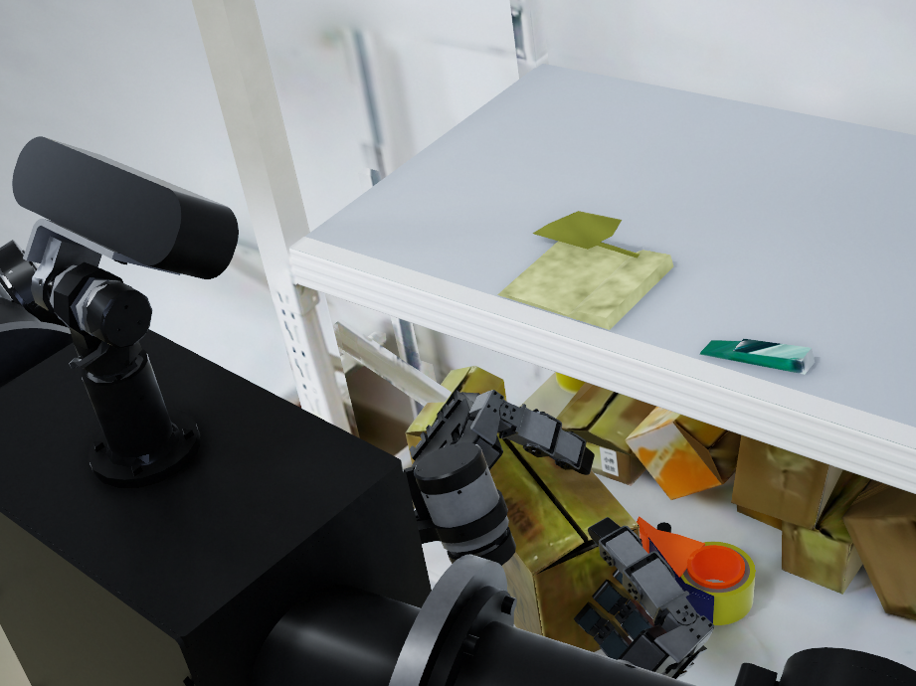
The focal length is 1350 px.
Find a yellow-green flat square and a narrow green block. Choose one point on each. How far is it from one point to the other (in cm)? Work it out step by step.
Yellow-green flat square: at (573, 287), depth ≈ 134.8 cm
Narrow green block: at (768, 357), depth ≈ 120.7 cm
Difference across the image ≈ 17.9 cm
Depth difference = 134.8 − 120.7 = 14.1 cm
Straight-line distance = √(difference across the image² + depth difference²) = √(17.9² + 14.1²) = 22.8 cm
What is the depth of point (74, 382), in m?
0.904
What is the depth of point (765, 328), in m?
1.261
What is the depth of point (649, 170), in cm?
151.8
